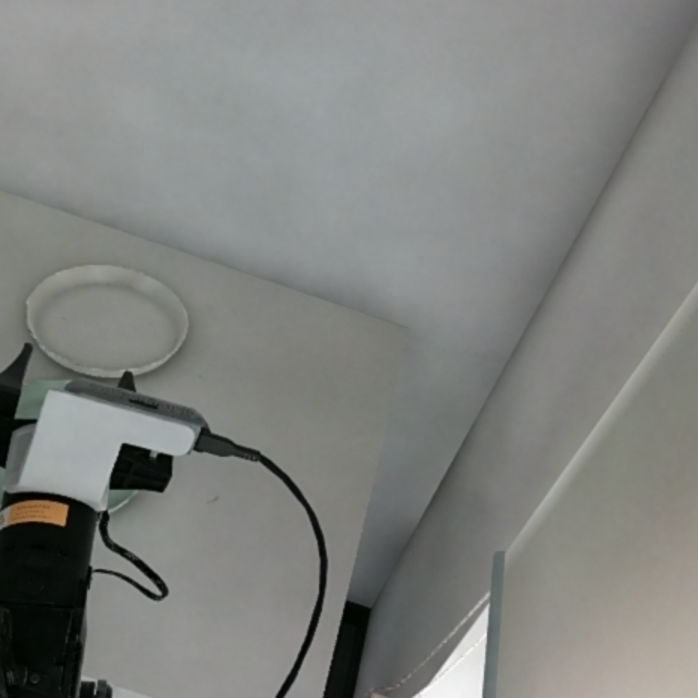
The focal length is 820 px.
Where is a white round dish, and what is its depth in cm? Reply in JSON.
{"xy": [74, 331], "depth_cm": 96.0}
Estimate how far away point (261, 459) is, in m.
0.506
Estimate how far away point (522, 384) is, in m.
1.006
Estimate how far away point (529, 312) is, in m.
1.067
